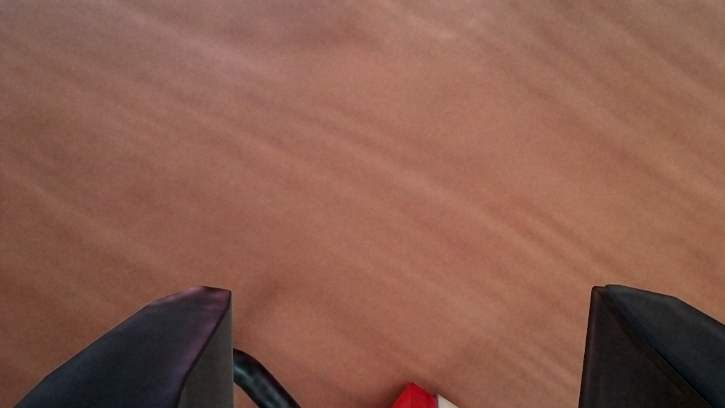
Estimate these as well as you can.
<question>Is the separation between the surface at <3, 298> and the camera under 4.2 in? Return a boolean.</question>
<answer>False</answer>
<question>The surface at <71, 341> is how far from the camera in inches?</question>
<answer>8.4 in.</answer>
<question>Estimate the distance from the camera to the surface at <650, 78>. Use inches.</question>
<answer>7.3 in.</answer>
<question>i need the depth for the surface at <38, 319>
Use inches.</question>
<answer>8.3 in.</answer>
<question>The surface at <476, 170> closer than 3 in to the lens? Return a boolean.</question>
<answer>False</answer>
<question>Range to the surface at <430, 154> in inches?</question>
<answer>7.6 in.</answer>
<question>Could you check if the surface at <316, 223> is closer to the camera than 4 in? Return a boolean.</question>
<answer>False</answer>
